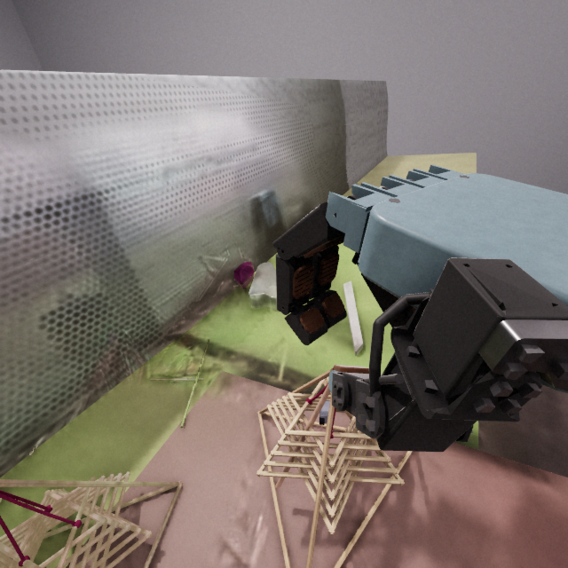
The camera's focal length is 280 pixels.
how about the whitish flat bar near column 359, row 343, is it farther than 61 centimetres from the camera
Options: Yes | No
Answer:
No
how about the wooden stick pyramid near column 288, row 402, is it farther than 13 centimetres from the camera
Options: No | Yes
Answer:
Yes
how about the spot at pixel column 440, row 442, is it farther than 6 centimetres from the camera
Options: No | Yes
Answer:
Yes
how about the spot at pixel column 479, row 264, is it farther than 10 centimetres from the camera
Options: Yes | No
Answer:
No
